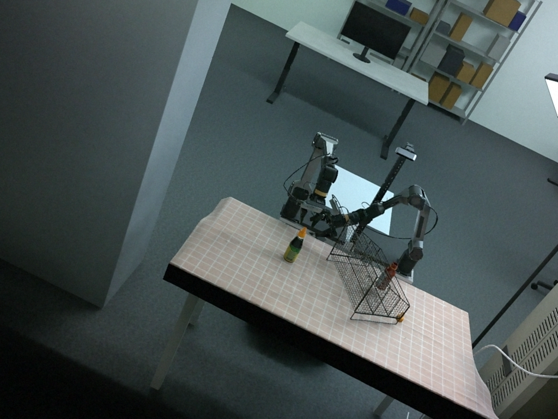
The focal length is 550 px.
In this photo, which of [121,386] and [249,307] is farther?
[121,386]

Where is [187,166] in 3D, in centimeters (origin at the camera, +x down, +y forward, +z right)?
(-31.7, 409.6, -68.0)

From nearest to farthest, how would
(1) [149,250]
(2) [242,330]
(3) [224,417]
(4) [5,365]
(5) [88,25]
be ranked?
(5) [88,25]
(4) [5,365]
(3) [224,417]
(2) [242,330]
(1) [149,250]

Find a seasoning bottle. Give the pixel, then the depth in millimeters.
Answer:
(293,244), 2301 millimeters

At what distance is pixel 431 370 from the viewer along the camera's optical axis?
7.077 feet

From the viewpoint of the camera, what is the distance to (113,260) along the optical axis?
8.455 ft

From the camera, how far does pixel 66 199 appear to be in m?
2.474

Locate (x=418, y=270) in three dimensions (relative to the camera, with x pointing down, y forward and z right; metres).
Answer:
(0.464, 4.189, 1.054)

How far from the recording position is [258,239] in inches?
94.49

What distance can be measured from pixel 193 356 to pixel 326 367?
2.457ft

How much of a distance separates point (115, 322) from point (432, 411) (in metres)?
1.528

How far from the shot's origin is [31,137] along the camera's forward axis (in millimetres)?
2362

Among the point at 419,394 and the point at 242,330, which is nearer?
the point at 419,394

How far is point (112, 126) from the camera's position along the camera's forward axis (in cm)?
224.4

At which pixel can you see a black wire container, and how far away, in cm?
[389,312], 223.8 cm

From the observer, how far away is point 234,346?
2.880 m

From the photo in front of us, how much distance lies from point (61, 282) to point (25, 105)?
35.54 inches

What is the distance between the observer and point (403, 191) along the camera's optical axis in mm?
2420

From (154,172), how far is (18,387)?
1.043 meters
